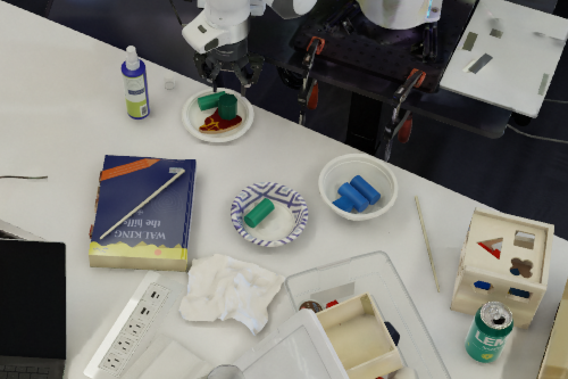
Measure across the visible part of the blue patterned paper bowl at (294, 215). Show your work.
True size: about 14.9 cm
Opposite edges: (230, 214), (307, 214)
Size in the image = 307 - 230 = 77 px
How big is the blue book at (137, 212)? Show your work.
True size: about 18.9 cm
Opposite edges: (94, 210), (191, 216)
Size in the image = sqrt((191 - 94)^2 + (216 - 210)^2) = 97 px
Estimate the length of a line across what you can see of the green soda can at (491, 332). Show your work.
True size: about 6.5 cm
Opposite edges: (471, 323), (507, 340)
Size in the image = sqrt((507 - 471)^2 + (340 - 323)^2) = 40 px
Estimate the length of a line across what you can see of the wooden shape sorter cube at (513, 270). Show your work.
True size: about 16.5 cm
Opposite edges: (460, 258), (547, 278)
Size in the image = sqrt((547 - 460)^2 + (278 - 258)^2) = 89 px
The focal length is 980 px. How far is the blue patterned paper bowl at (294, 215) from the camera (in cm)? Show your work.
Distance = focal length * true size / size in the image = 980 * 14.9 / 77 = 189.6 cm
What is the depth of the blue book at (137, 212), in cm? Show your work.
Distance = focal length * true size / size in the image = 980 * 18.9 / 97 = 190.9 cm
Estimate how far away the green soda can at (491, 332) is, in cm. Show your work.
Distance = focal length * true size / size in the image = 980 * 6.5 / 40 = 159.2 cm
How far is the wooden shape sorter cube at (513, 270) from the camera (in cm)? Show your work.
Distance = focal length * true size / size in the image = 980 * 16.5 / 89 = 181.7 cm
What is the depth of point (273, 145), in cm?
205.4
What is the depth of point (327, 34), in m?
2.028
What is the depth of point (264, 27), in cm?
206.1
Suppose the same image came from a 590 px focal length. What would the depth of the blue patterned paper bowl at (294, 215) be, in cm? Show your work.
Distance = focal length * true size / size in the image = 590 * 14.9 / 77 = 114.2 cm
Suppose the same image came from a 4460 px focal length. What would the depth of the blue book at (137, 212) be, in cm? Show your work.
Distance = focal length * true size / size in the image = 4460 * 18.9 / 97 = 869.0 cm
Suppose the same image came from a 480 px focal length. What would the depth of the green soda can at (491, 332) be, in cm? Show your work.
Distance = focal length * true size / size in the image = 480 * 6.5 / 40 = 78.0 cm
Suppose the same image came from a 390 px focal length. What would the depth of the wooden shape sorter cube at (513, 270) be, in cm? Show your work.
Distance = focal length * true size / size in the image = 390 * 16.5 / 89 = 72.3 cm
